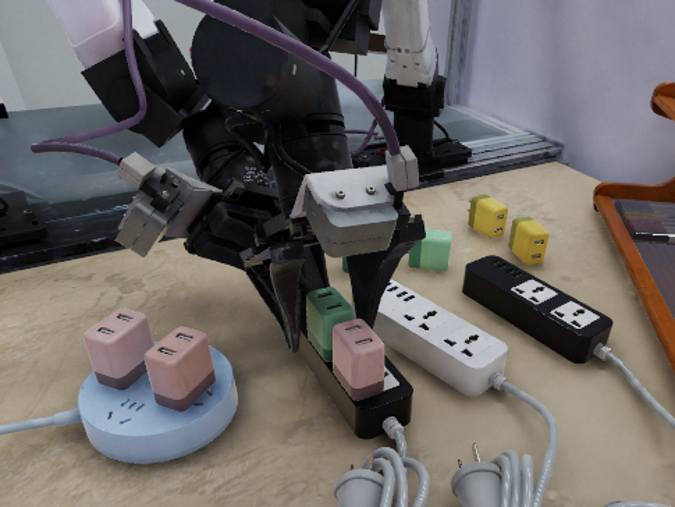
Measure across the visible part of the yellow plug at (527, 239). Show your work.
Real size: about 5.2 cm
Edge pixels: (523, 261), (532, 218)
Apparent size = sqrt((532 - 523)^2 + (261 - 218)^2) = 44 px
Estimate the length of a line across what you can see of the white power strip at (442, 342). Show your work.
Real size: about 5.8 cm
Edge pixels: (427, 369), (457, 316)
Apparent size = sqrt((457 - 427)^2 + (369 - 316)^2) = 61 px
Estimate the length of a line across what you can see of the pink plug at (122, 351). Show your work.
Real size: about 5.3 cm
Edge pixels: (111, 315), (132, 384)
Apparent size = sqrt((132 - 111)^2 + (384 - 315)^2) = 72 px
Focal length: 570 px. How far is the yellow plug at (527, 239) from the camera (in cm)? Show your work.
Depth = focal length * real size / apparent size = 570 * 5.2 / 44 = 67.4 cm
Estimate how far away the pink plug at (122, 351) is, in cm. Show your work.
Depth = focal length * real size / apparent size = 570 * 5.3 / 72 = 42.0 cm
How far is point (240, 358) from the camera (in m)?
0.504
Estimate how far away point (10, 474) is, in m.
0.390
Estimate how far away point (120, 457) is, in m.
0.401
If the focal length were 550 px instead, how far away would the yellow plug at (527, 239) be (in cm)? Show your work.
Depth = focal length * real size / apparent size = 550 * 5.2 / 44 = 65.0 cm
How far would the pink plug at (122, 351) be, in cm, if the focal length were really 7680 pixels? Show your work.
Depth = focal length * real size / apparent size = 7680 * 5.3 / 72 = 565.3 cm
